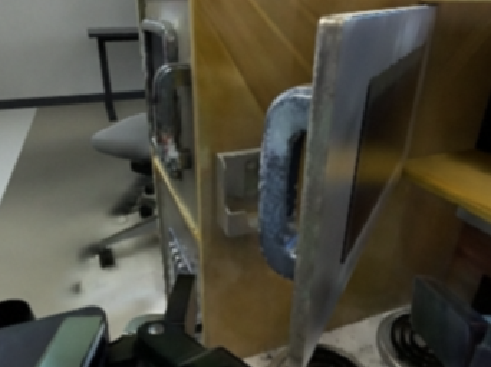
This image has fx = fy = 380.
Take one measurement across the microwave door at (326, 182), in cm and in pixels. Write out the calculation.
Actual span ~ 17.1 cm
Opposite edges: (287, 366), (363, 11)
Span in pixels = sqrt((363 - 287)**2 + (366 - 11)**2) = 363 px
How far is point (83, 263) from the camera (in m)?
1.575
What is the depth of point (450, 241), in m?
0.549
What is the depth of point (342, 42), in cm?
13.1
